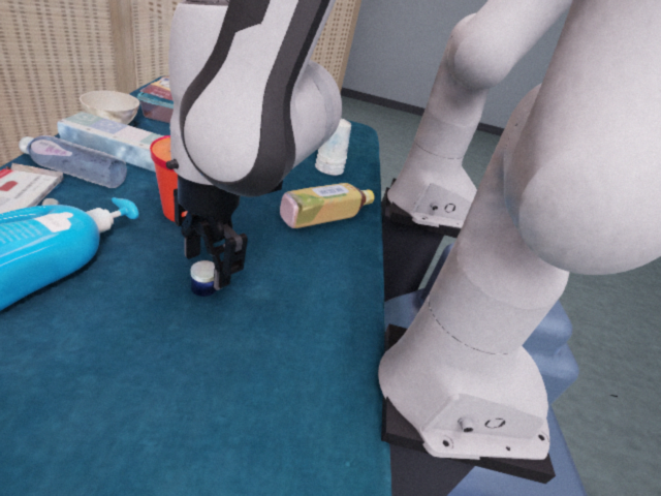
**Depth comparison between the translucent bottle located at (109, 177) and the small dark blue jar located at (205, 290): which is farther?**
The translucent bottle.

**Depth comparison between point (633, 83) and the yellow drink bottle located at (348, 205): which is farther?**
The yellow drink bottle located at (348, 205).

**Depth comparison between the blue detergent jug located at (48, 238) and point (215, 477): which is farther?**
The blue detergent jug located at (48, 238).

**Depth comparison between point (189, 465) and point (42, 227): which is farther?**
Point (42, 227).

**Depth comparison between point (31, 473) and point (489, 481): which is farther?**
Point (489, 481).

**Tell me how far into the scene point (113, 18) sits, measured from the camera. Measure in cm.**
About 125.9 cm.

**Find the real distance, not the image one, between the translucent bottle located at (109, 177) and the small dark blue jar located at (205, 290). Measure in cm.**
About 31.7 cm.

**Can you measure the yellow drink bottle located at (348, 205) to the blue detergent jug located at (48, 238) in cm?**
About 49.8 cm.

